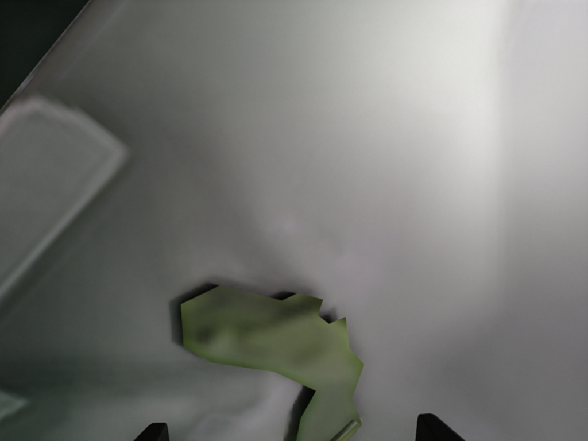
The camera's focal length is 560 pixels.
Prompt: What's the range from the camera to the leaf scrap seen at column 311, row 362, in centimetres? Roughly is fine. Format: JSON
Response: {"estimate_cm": 13}

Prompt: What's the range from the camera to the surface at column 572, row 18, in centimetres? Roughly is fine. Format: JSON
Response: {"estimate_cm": 10}

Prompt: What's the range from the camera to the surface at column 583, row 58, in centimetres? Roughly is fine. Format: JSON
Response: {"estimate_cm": 11}

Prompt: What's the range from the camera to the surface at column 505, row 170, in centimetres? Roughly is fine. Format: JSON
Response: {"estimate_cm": 12}

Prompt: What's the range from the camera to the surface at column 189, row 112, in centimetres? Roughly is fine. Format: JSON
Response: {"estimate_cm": 10}

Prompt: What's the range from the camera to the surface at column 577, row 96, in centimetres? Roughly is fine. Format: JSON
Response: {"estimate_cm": 11}

